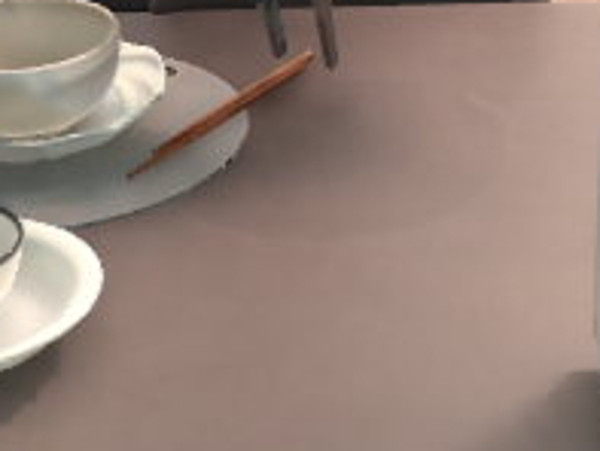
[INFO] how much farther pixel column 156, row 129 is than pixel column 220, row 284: 0.22 m.
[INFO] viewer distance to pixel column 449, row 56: 1.53 m.
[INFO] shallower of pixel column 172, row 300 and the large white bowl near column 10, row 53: Pixel column 172, row 300.
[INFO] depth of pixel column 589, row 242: 1.23 m.
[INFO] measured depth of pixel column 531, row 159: 1.34 m.
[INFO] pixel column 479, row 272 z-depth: 1.20 m.
